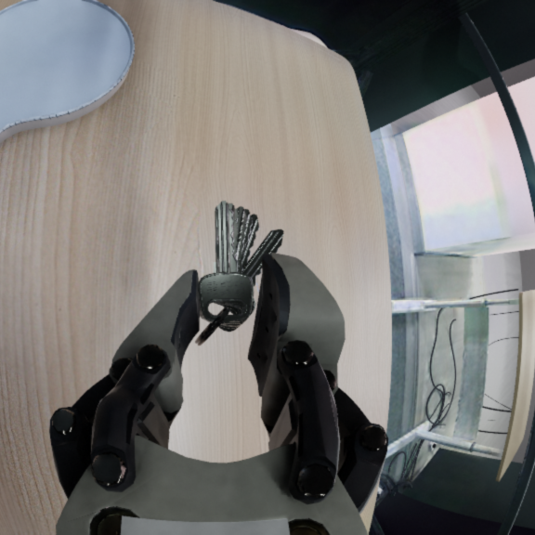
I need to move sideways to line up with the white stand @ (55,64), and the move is 157 mm left.
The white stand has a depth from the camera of 201 mm.
